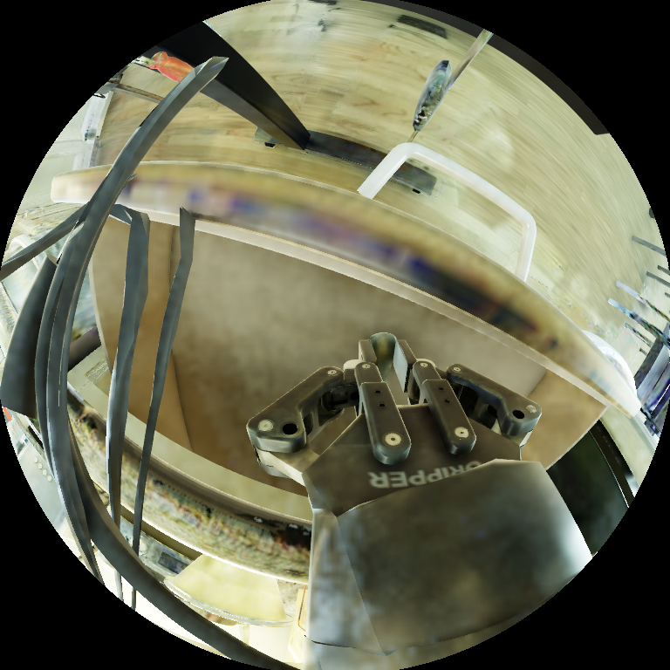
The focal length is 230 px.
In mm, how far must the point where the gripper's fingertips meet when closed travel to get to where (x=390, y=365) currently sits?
15

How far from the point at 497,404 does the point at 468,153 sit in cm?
97.6

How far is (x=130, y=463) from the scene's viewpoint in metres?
0.072

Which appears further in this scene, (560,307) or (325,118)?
(560,307)

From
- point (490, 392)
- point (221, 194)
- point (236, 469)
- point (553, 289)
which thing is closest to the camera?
point (221, 194)

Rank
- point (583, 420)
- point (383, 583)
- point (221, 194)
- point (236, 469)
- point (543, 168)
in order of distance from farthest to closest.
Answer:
point (543, 168), point (236, 469), point (583, 420), point (221, 194), point (383, 583)

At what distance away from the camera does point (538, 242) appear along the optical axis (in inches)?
27.42

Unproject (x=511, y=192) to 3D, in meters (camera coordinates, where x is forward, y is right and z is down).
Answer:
(0.630, 0.710, -0.573)

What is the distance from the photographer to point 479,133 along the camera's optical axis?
542 millimetres

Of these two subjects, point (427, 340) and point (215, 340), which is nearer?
point (427, 340)

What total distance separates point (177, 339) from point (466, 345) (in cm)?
29.7

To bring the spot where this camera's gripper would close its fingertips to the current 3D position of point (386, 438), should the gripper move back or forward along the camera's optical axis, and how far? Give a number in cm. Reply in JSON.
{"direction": "back", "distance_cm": 10.0}

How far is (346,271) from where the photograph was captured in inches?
3.23

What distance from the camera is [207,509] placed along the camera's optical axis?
75mm

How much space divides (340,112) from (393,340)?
3.032ft

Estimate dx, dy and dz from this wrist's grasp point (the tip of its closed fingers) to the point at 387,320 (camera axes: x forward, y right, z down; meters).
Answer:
(0.017, 0.008, -0.023)

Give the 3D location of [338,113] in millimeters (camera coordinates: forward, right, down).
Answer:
(592, 14, -813)

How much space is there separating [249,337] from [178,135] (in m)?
1.205

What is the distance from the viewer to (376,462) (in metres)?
0.067

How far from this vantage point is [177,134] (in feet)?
2.057

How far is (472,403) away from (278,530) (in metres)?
0.121

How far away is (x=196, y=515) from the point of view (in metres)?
0.071

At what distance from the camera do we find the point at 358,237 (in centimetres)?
5.4

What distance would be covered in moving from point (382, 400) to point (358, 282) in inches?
4.25

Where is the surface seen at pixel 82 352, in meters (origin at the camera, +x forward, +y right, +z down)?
(0.133, -0.246, 0.017)

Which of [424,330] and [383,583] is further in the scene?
[424,330]

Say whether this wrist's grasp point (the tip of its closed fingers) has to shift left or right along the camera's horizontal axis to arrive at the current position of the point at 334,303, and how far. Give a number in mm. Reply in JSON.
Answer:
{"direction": "left", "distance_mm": 34}
